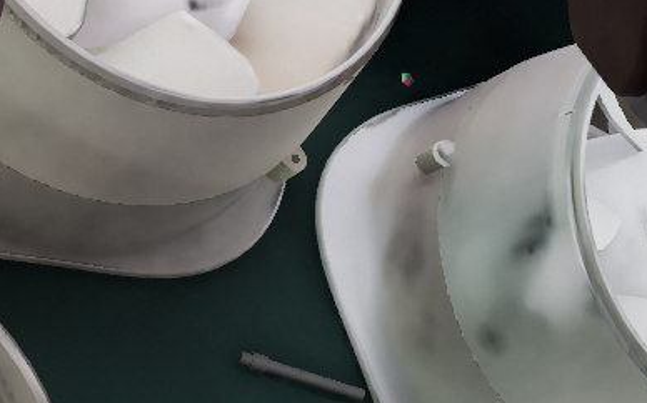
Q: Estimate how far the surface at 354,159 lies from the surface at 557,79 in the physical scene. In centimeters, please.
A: Approximately 8.1 cm
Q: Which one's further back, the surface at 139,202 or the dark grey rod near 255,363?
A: The dark grey rod near 255,363
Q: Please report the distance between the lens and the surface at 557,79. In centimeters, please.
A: Approximately 31.5 cm
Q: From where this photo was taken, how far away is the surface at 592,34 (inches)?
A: Approximately 5.3 in
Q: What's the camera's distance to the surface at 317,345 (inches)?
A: Approximately 14.1 in
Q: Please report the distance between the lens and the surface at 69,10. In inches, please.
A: Approximately 9.9 in
